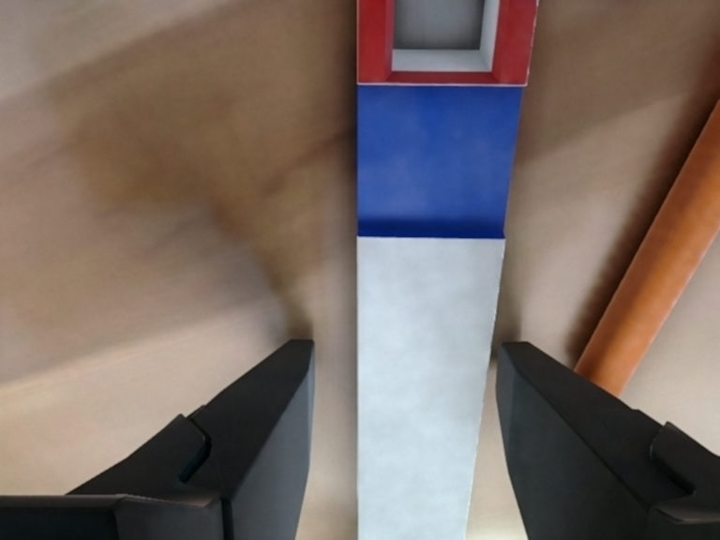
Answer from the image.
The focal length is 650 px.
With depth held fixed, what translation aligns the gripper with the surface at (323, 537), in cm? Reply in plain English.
Go 1.6 centimetres to the left and 4.7 centimetres down.

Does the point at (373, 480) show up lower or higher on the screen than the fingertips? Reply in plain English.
The point at (373, 480) is lower in the image.

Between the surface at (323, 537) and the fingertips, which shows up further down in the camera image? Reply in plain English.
In the camera image, the surface at (323, 537) appears further down.

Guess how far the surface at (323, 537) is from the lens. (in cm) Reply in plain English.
Depth: 14.0 centimetres.

